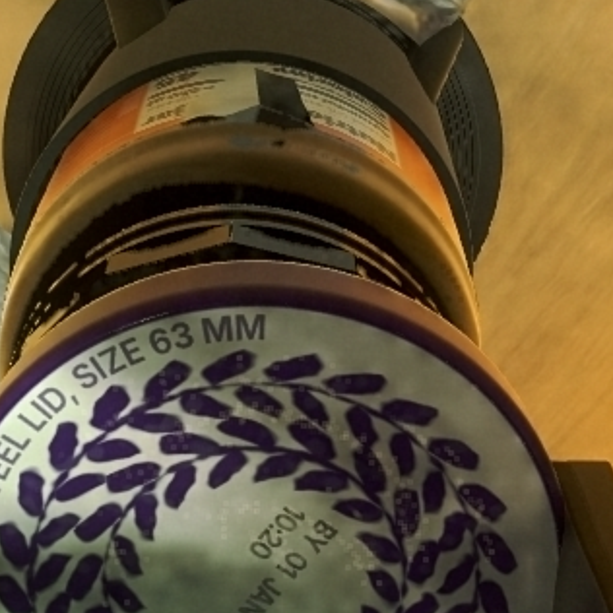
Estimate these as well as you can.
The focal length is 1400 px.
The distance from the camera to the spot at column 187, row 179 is 7.1in.
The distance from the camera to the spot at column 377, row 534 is 5.7in.
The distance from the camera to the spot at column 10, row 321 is 7.4in.
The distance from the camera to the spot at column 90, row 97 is 9.0in.
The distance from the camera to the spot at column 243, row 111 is 7.8in.
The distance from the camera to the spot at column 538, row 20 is 11.4in.
